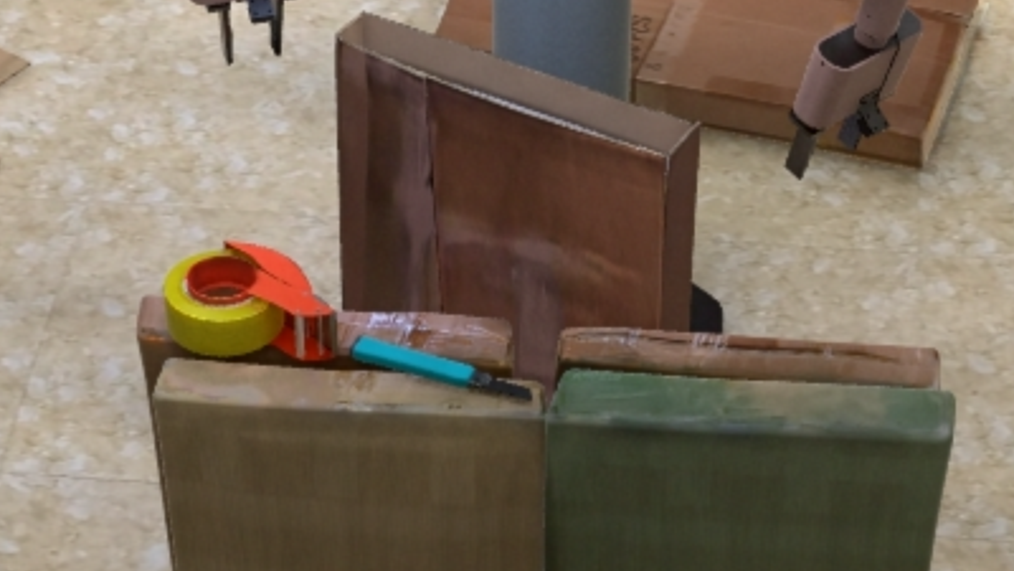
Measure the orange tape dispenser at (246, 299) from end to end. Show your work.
Actual size ≈ 17.7 cm
Endpoints: (164, 295), (326, 303)
Apparent size = sqrt((326 - 164)^2 + (303 - 295)^2) = 162 px
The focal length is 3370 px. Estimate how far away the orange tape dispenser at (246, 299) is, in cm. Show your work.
Depth = focal length * actual size / apparent size = 3370 * 17.7 / 162 = 368.2 cm
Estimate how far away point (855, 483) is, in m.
3.553
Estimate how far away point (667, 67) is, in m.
5.081
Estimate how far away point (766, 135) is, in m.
5.039
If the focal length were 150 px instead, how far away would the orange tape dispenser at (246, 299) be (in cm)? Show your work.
Depth = focal length * actual size / apparent size = 150 * 17.7 / 162 = 16.4 cm
